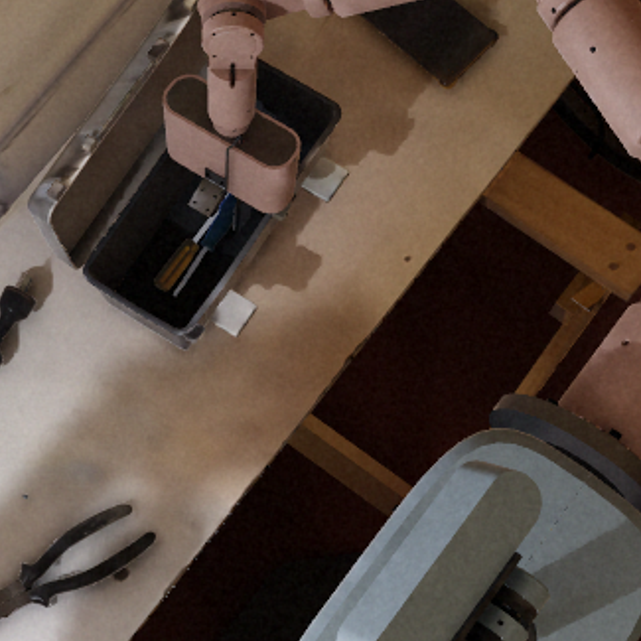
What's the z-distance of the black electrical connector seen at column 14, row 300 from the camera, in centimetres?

168 cm

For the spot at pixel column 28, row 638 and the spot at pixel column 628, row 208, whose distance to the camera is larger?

the spot at pixel column 628, row 208

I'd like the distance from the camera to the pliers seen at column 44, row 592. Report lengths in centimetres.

160 cm

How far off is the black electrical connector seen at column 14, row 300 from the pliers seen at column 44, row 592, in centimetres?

32 cm

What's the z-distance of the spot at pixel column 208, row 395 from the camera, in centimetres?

170 cm

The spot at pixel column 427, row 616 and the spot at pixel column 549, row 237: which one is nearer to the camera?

the spot at pixel column 427, row 616

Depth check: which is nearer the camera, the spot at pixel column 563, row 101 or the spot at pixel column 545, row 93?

the spot at pixel column 545, row 93

